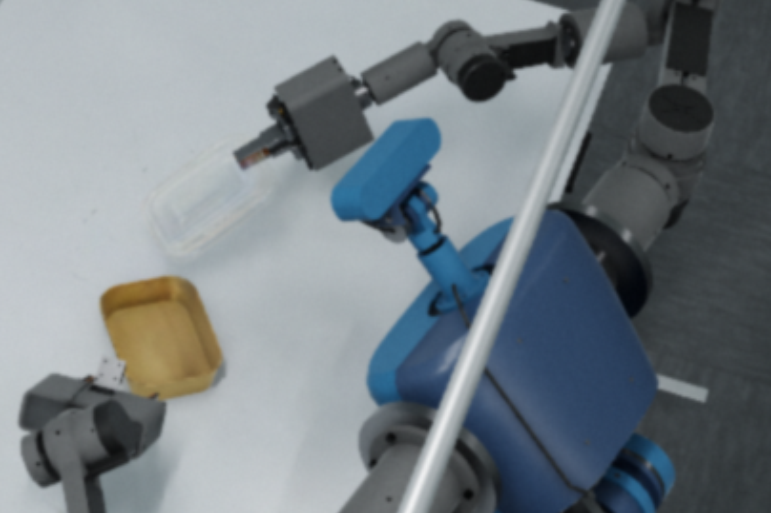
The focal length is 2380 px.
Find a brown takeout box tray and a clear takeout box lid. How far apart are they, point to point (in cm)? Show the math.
Brown takeout box tray: at (176, 361), depth ≈ 283.3 cm
Clear takeout box lid: at (195, 214), depth ≈ 287.6 cm
Offset across the image ≈ 17.7 cm
Depth offset = 287.6 - 283.3 = 4.3 cm
Total distance = √(offset across the image² + depth offset²) = √(17.7² + 4.3²) = 18.2 cm
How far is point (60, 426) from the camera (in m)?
2.373
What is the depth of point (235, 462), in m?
2.753
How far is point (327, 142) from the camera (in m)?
2.910
